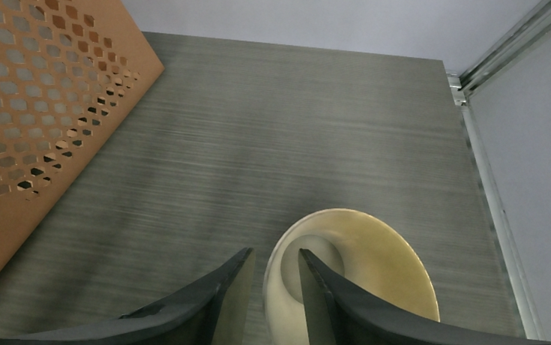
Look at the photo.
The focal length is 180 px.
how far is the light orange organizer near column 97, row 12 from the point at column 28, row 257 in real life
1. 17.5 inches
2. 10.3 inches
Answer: 2
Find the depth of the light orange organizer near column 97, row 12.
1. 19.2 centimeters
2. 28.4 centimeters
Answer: 1
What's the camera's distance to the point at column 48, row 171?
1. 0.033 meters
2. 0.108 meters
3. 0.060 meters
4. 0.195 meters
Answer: 4
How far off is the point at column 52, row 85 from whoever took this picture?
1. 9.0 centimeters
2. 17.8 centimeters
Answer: 2
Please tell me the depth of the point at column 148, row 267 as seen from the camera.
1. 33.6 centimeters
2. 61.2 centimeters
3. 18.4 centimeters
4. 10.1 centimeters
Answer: 3
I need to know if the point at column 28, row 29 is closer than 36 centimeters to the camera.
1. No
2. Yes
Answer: 2
